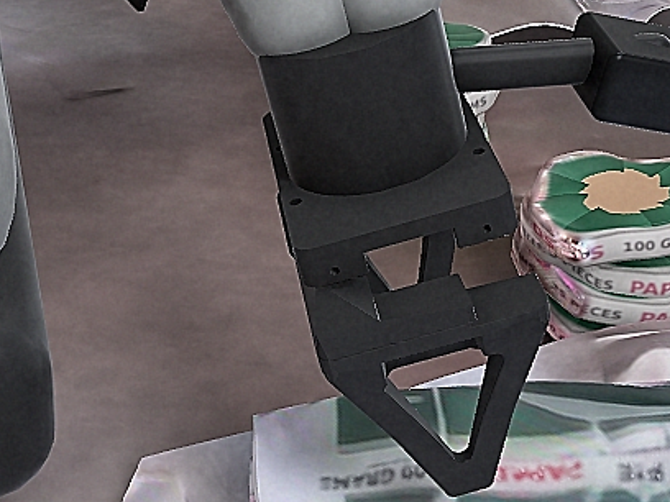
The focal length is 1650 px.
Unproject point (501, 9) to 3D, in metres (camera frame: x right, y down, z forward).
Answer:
(0.106, -0.154, 1.051)

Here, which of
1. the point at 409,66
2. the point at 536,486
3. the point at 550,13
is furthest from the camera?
the point at 550,13

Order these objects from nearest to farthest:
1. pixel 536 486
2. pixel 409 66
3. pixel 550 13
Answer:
pixel 409 66, pixel 536 486, pixel 550 13

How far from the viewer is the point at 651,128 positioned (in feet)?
1.637

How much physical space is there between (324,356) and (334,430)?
0.120 meters

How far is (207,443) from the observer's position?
65.6cm

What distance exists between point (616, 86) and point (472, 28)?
0.397m

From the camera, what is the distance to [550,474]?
56.9 centimetres

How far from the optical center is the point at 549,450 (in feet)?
1.895

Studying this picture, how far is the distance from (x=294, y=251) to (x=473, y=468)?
9.5cm

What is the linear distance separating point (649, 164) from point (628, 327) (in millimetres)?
96

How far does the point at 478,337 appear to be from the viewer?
47.2cm

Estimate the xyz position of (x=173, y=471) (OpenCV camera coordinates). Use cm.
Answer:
(-6.2, 8.5, 64.0)

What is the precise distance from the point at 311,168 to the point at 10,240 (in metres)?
0.154

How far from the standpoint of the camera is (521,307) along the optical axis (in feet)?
1.541

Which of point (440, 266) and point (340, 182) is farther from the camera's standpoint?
point (440, 266)

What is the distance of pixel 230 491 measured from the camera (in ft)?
2.123

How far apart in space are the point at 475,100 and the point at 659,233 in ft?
0.565

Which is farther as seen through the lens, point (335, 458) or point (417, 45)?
point (335, 458)

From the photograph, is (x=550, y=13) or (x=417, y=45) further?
(x=550, y=13)

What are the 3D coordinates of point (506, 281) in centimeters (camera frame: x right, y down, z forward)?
(5.0, 0.9, 48.3)

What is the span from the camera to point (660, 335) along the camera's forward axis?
70.0 cm

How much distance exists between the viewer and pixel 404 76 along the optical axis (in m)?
0.475
